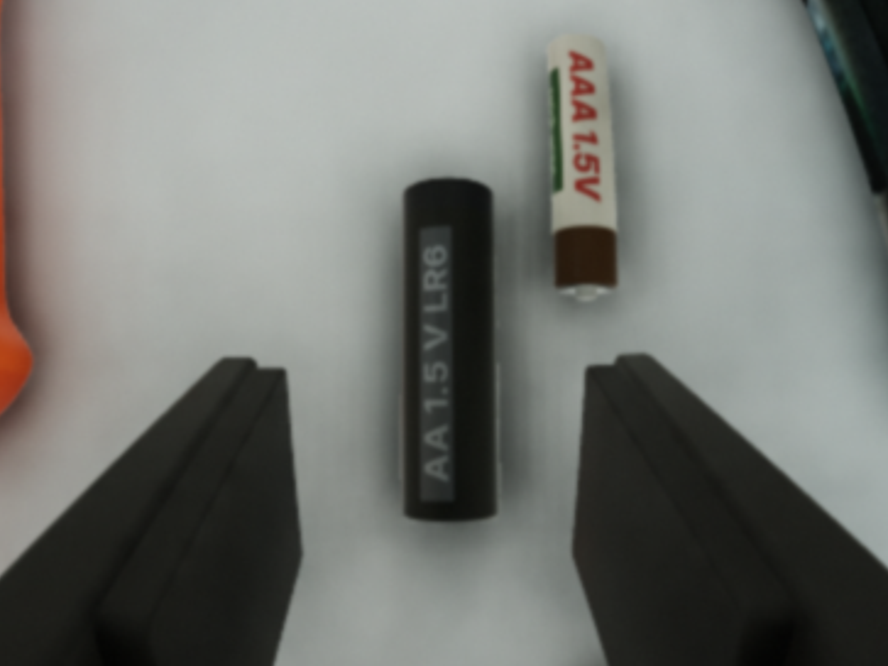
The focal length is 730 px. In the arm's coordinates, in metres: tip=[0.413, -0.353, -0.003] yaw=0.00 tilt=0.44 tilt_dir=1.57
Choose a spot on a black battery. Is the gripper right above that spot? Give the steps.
Black battery: at (458, 476)
Spot straight below the gripper: (434, 462)
Error right in the picture ≈ 0.003 m
Error up in the picture ≈ -0.002 m
Picture right, in the arm's axes = (cos(yaw), sin(yaw)) = (cos(0.00), sin(0.00)) = (1.000, 0.000)
Picture up, in the arm's axes = (-sin(yaw), cos(yaw)) = (0.000, 1.000)
Move = error right × picture right + error up × picture up = 0.003 × (1.000, 0.000) + (-0.002) × (0.000, 1.000) = (0.003, -0.002) m
New position = tip + move = (0.413, -0.353) + (0.003, -0.002) = (0.416, -0.355) m
Distance to move = √(0.003² + (-0.002)²) = 0.004 m
Lined up (within 0.02 m)? 0.004 < 0.02, so yes
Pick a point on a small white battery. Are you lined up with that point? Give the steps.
Small white battery: at (583, 199)
Spot straight below the gripper: (434, 462)
Error right in the picture ≈ 0.023 m
Error up in the picture ≈ 0.039 m
Picture right, in the arm's axes = (cos(yaw), sin(yaw)) = (cos(0.00), sin(0.00)) = (1.000, 0.000)
Picture up, in the arm's axes = (-sin(yaw), cos(yaw)) = (0.000, 1.000)
Move = error right × picture right + error up × picture up = 0.023 × (1.000, 0.000) + 0.039 × (0.000, 1.000) = (0.023, 0.039) m
New position = tip + move = (0.413, -0.353) + (0.023, 0.039) = (0.436, -0.314) m
Distance to move = √(0.023² + 0.039²) = 0.045 m
Lined up (within 0.02 m)? 0.045 ≥ 0.02, so no
